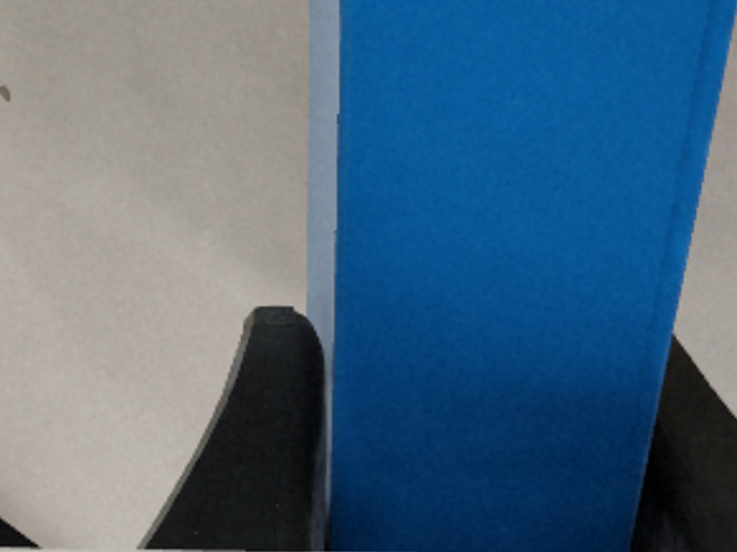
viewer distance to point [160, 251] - 0.33 m.
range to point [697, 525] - 0.11 m.
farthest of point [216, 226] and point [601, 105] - Point [216, 226].
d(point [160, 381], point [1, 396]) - 0.07 m.
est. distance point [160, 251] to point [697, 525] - 0.24 m.
